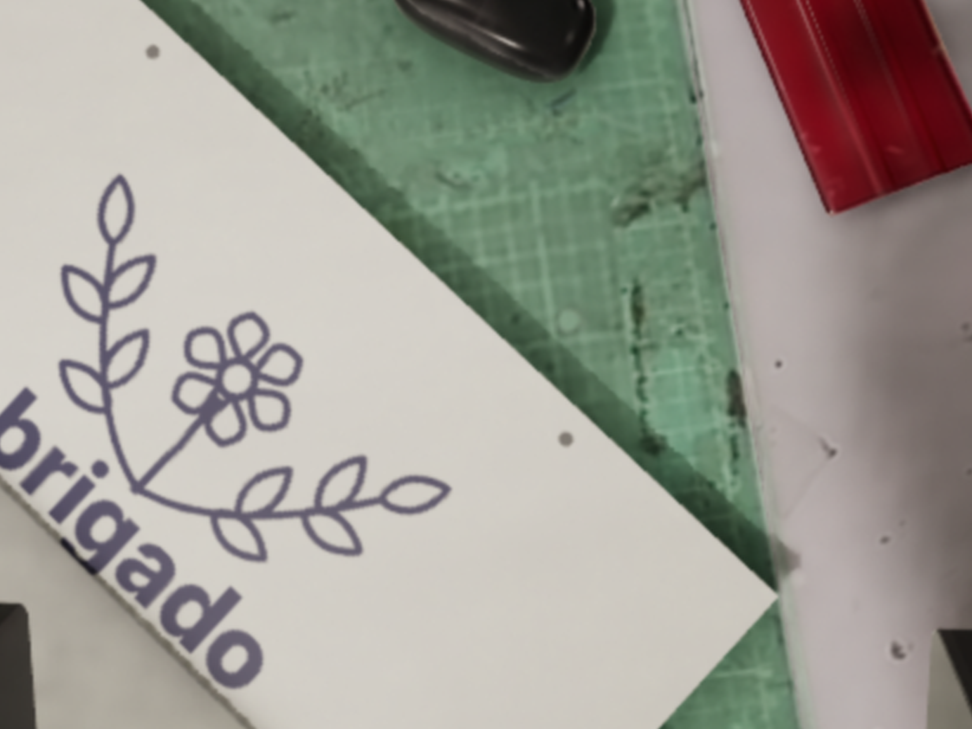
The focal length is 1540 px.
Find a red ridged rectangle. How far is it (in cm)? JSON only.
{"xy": [883, 76], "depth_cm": 54.5}
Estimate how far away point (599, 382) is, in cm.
52.6
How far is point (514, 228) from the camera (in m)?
0.534
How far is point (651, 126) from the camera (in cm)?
54.1
